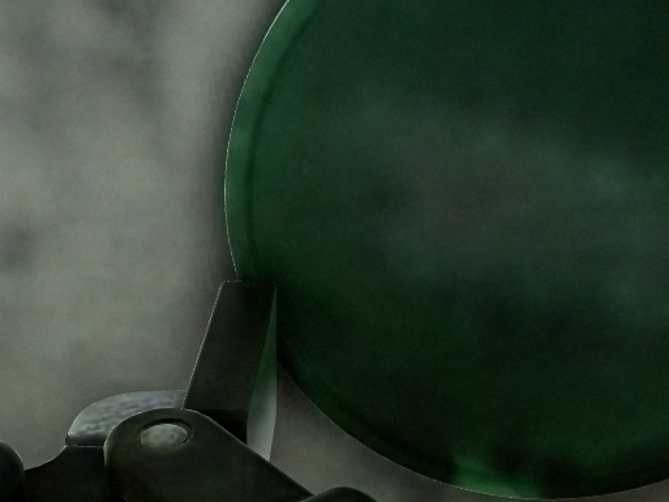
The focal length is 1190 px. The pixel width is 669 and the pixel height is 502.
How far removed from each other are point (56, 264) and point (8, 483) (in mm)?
60

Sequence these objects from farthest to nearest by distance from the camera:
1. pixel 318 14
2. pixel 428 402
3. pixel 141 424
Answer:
pixel 428 402 > pixel 318 14 > pixel 141 424

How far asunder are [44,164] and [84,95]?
11 mm

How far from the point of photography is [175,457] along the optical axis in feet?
0.364

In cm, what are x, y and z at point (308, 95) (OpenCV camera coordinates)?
(-0.3, -1.9, 14.8)

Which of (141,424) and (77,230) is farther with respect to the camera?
(77,230)

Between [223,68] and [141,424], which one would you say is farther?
[223,68]

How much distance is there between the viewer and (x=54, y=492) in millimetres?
116

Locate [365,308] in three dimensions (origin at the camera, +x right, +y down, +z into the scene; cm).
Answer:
(0.4, 0.8, 15.9)

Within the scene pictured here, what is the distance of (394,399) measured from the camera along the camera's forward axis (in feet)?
0.538

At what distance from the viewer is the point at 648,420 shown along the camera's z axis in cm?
16.3

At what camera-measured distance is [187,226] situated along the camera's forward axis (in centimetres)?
16.2

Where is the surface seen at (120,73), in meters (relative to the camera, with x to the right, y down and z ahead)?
(-0.027, -0.023, 0.154)

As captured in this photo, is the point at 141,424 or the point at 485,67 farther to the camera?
the point at 485,67

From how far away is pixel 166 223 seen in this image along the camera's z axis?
162 millimetres

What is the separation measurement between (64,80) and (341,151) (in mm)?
37

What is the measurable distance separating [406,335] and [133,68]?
5.0 centimetres

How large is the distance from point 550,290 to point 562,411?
1.9cm

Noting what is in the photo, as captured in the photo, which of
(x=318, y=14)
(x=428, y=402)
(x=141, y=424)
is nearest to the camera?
(x=141, y=424)

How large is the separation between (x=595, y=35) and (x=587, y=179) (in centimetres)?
1.8

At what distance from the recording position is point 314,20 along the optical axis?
0.144 metres

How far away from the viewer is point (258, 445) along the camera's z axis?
0.455ft

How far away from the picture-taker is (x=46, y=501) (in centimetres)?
11.5
